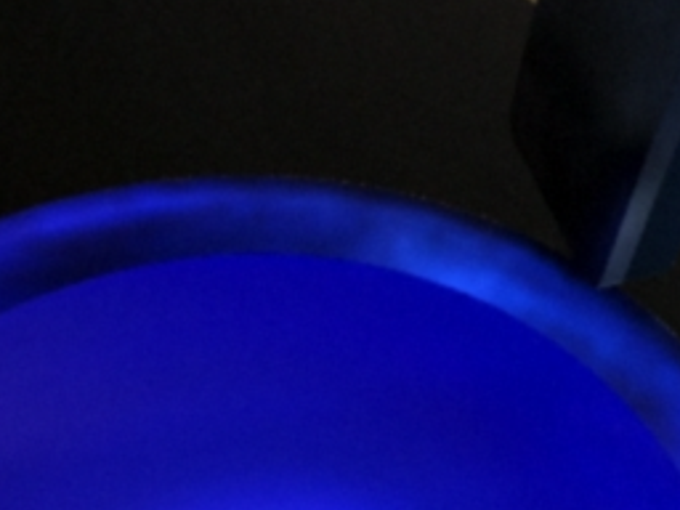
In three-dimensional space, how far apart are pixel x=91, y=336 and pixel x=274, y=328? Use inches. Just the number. 0.6
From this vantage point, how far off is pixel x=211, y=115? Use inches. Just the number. 7.9
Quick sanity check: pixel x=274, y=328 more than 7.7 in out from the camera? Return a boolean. False
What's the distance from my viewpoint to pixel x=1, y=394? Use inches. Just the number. 3.7
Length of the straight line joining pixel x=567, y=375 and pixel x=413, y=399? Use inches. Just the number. 0.5
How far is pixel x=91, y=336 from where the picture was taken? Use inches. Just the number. 3.8
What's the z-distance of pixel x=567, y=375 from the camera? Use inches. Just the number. 3.7
